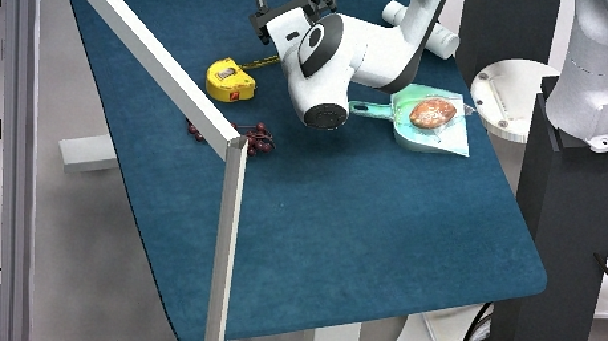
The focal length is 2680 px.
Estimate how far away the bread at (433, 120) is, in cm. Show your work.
Physical span ≈ 7.2 cm
Opposite edges: (426, 135), (444, 97)
Span in the image = √((444 − 426)² + (135 − 97)²) = 42 px
Depth = focal length × physical span / span in the image = 2680 × 7.2 / 42 = 459.4 cm
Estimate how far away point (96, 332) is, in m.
5.05
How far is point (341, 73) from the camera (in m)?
4.17
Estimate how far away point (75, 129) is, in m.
5.42
